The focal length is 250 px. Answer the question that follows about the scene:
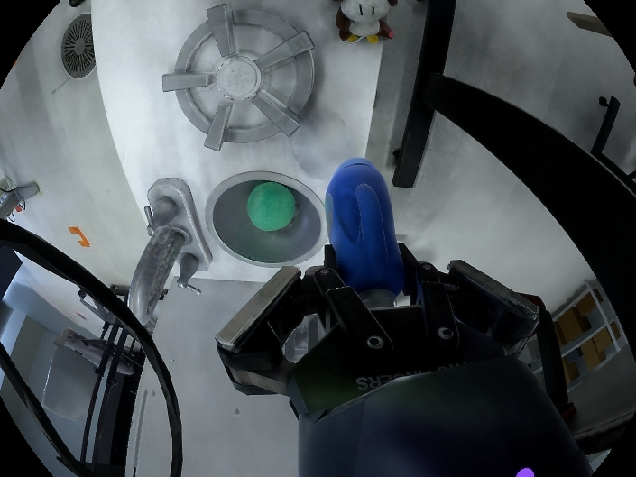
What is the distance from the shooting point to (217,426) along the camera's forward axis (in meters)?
0.228

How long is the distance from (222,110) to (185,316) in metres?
0.309

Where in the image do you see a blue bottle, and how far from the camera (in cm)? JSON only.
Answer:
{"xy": [354, 197], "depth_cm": 15.5}

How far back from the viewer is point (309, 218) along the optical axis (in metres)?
0.353

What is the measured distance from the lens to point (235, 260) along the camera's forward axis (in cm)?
36.0

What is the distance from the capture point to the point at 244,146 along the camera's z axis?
236mm

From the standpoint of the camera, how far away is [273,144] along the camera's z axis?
23.6cm

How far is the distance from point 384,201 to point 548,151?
0.219 meters

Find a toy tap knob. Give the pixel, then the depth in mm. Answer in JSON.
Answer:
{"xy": [163, 210], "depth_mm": 242}

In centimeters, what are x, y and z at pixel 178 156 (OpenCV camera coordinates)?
(-15.9, -9.3, 23.7)

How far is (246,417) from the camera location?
9.56 inches

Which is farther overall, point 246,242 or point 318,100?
point 246,242

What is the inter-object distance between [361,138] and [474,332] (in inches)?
8.15

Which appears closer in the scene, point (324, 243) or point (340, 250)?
point (340, 250)

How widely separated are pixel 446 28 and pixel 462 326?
629 millimetres

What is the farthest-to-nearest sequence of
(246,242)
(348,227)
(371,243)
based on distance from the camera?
(246,242), (348,227), (371,243)

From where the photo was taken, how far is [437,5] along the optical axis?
12.66 inches

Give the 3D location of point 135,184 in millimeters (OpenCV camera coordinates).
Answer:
(-240, -72, 257)

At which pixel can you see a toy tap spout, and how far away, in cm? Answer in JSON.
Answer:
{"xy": [161, 256], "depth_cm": 17.9}

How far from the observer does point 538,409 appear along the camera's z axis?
0.025 m
